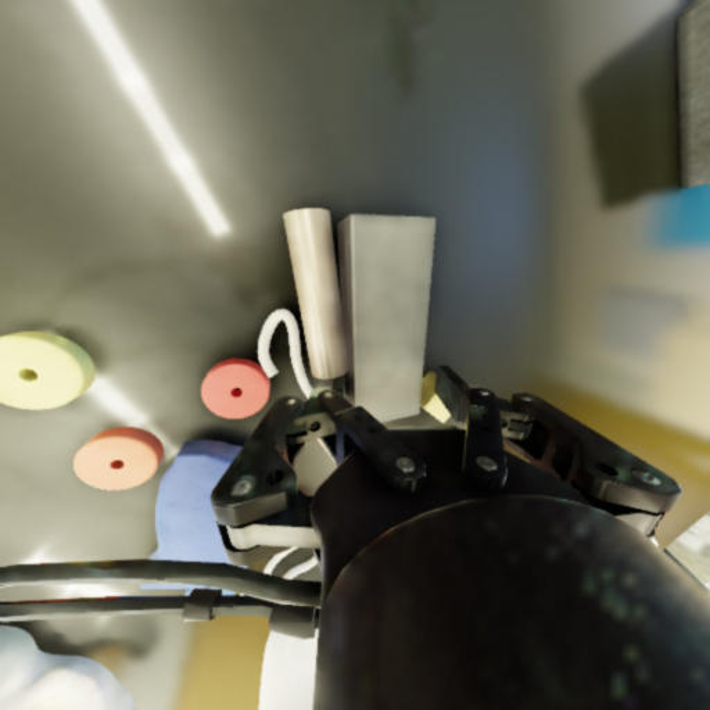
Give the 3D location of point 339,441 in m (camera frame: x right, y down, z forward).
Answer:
(-0.007, 0.038, 0.104)

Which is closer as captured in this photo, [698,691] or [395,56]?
[698,691]

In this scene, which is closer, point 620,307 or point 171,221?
point 171,221

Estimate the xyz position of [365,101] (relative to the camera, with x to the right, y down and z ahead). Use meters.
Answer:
(0.005, -0.133, 0.123)

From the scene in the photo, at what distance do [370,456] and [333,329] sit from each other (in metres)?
0.074

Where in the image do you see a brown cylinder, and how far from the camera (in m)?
[312,243], 0.115 m

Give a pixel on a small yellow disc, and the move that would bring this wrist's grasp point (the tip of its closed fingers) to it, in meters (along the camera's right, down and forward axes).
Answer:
[52, 368], offset (-0.166, -0.008, -0.065)

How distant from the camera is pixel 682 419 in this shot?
1.326 ft

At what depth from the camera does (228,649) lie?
228mm

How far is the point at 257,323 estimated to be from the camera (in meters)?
0.141

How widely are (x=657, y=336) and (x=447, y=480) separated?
412 mm

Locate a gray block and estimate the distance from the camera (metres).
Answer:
(400, 279), 0.132 metres

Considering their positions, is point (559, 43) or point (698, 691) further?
point (559, 43)

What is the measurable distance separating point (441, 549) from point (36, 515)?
0.232 m

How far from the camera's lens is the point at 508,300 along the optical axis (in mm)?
197

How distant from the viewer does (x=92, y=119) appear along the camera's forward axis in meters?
0.097

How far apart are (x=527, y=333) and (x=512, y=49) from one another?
0.190 metres

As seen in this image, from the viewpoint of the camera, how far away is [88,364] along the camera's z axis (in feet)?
0.387

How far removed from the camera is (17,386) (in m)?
0.108

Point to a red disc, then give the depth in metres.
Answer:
(219, 387), 0.136 metres

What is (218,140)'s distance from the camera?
0.110m

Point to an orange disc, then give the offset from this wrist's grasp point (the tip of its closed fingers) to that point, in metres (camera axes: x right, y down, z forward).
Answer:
[96, 466], offset (-0.167, 0.047, -0.045)
